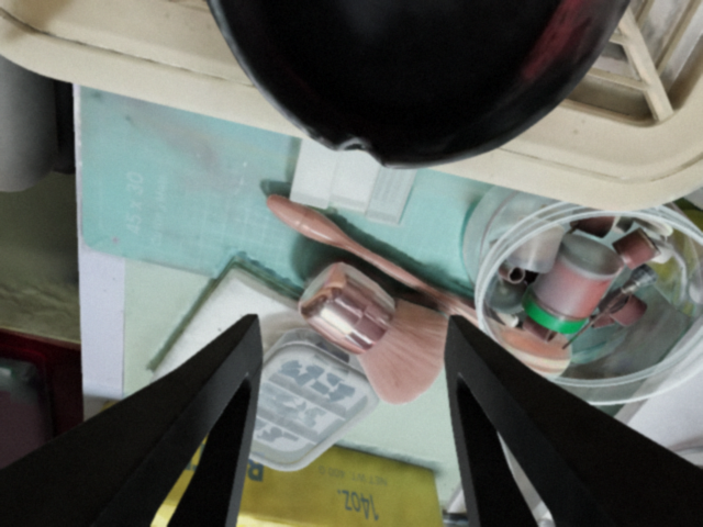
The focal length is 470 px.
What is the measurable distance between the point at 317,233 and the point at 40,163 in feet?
1.231

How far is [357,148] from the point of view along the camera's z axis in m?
0.114

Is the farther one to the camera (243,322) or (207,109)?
(207,109)

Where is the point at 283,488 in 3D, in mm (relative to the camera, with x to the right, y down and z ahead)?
(-43, 142, 299)

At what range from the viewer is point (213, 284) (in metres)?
0.257

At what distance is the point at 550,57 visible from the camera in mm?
108

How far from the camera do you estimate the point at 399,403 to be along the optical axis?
9.39 inches

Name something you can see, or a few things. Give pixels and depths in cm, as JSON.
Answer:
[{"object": "pink brush", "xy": [414, 355], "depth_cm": 22.9}, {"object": "small reddish-brown block", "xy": [628, 250], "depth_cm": 20.3}, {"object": "small jar", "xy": [588, 284], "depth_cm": 19.9}, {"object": "long pink utensil", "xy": [328, 235], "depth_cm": 22.7}]

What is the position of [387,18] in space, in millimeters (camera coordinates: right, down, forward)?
(9, -60, 116)

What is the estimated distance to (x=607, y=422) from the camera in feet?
0.213

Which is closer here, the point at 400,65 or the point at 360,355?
the point at 400,65

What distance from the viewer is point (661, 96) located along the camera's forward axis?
0.133m

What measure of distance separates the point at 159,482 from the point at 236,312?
19.7cm

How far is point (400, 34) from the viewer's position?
0.391ft

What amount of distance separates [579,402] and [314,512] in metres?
0.266

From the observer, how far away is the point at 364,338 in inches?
8.97

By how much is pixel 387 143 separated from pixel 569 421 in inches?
2.83

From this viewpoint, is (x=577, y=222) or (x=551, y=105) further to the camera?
(x=577, y=222)
